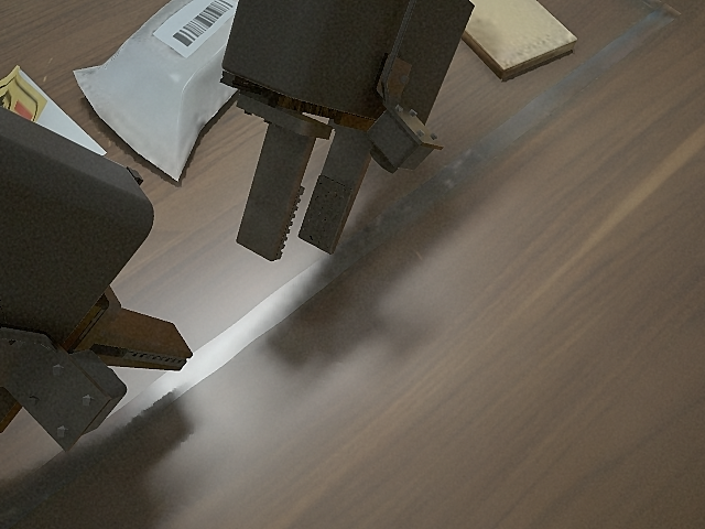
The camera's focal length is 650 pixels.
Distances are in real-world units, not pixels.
From the spot at pixel (470, 305) to the spot at pixel (621, 381) it is 0.100 metres.
Measured from the camera, the spot at pixel (106, 246) is 0.233 metres away.
The depth at the spot at pixel (692, 325) is 0.416 metres.
Between the spot at pixel (94, 498) and the spot at pixel (621, 381), the one that lies farther from the camera is the spot at pixel (621, 381).
The range from the camera to the spot at pixel (470, 305) is 0.408 metres.
